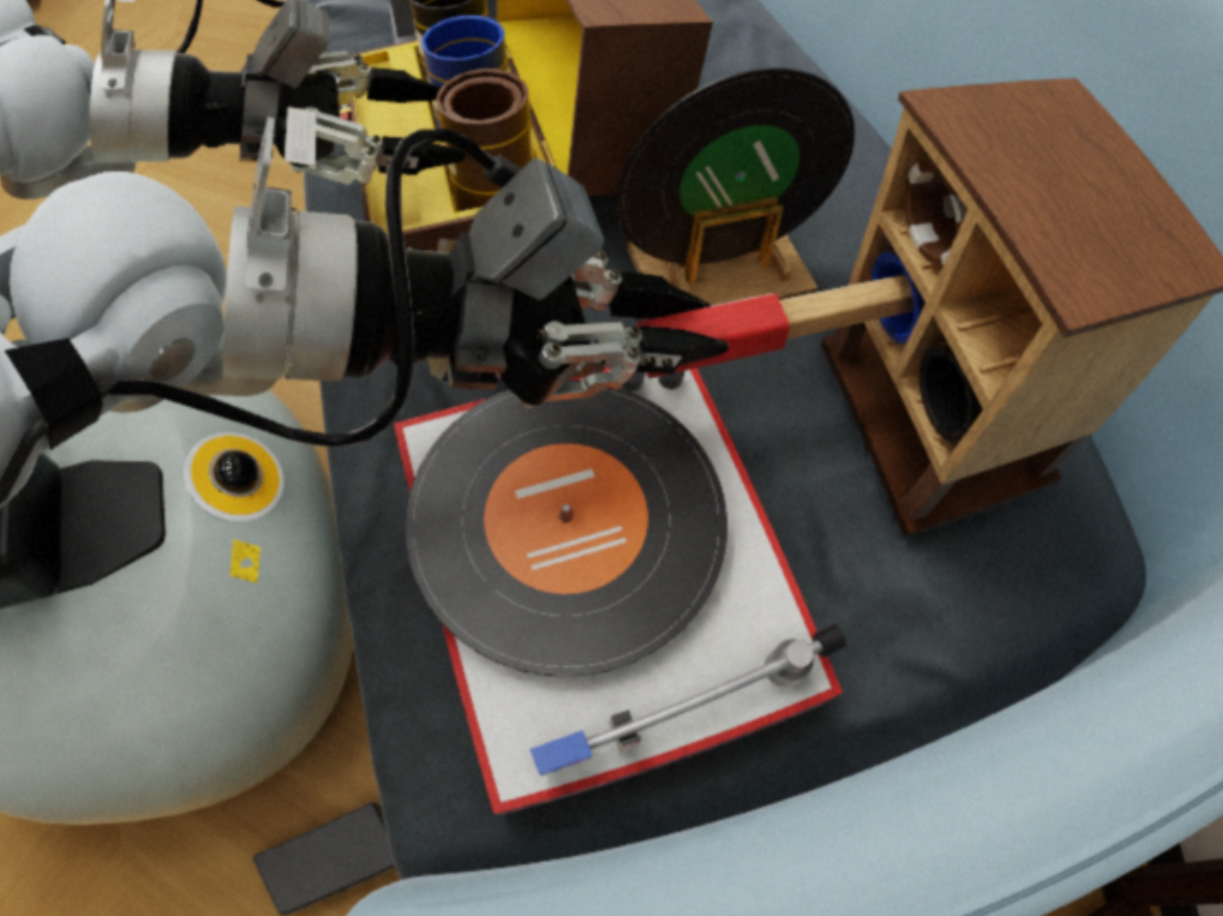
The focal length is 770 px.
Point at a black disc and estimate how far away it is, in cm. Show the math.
Pixel: (640, 601)
Edges: (405, 535), (727, 530)
Apparent size = √((727 - 405)² + (535 - 530)²) = 322 px
Physical size ≈ 17.3 cm
Depth = focal length × physical size / apparent size = 770 × 17.3 / 322 = 41.4 cm
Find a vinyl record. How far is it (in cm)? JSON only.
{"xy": [702, 139], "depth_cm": 44.8}
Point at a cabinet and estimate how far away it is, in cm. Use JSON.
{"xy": [1024, 309], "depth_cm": 34.8}
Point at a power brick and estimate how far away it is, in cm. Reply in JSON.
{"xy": [314, 873], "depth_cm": 65.8}
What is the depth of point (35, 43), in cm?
38.3
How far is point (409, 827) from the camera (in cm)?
38.6
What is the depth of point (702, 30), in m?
0.442
